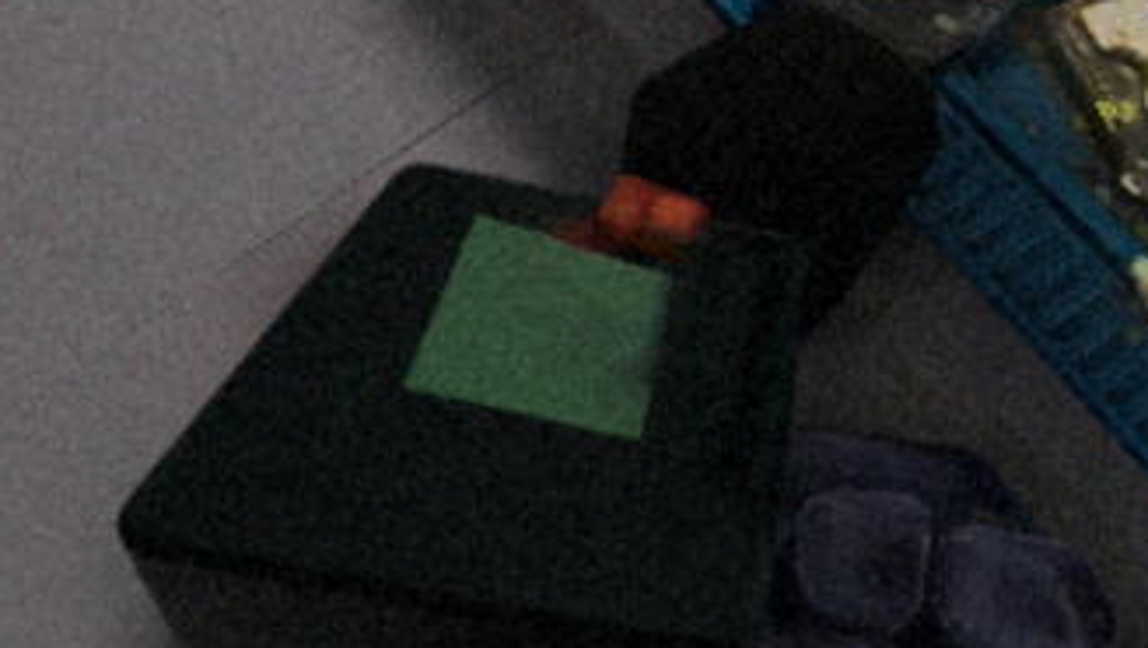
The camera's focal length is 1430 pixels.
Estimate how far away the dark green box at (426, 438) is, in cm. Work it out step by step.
Real size ≈ 8.0 cm
Edge pixels: (199, 410), (779, 484)
Size in the image = √((779 − 199)² + (484 − 410)²) = 585 px
Distance from the camera = focal length × real size ÷ size in the image = 1430 × 8.0 ÷ 585 = 19.6 cm
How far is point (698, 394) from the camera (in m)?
0.201
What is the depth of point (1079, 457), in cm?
25.7
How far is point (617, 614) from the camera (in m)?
0.182
